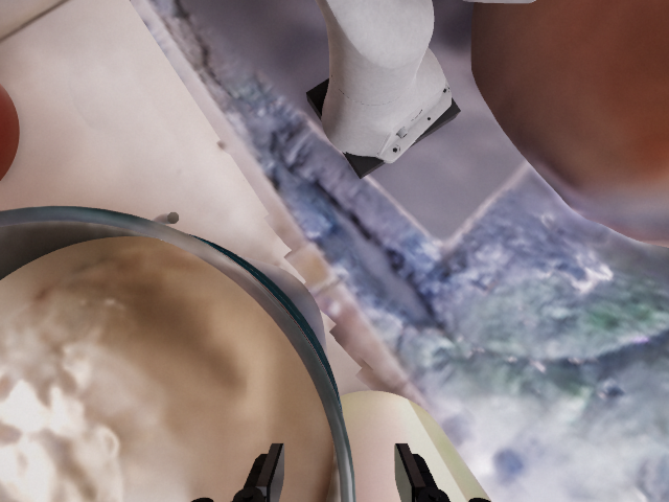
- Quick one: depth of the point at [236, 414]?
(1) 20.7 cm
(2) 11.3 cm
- (1)
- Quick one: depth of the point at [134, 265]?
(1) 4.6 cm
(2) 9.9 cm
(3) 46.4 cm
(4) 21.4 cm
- (4)
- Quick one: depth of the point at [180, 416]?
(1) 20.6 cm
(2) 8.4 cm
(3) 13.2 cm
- (1)
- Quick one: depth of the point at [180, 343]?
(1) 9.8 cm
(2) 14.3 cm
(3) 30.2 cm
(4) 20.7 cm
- (4)
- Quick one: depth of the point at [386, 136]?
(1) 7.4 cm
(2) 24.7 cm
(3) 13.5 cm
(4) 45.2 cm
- (4)
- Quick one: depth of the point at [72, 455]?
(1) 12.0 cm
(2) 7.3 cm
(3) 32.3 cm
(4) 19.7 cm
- (4)
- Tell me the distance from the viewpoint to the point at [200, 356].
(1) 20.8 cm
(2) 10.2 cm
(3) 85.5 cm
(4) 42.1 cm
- (1)
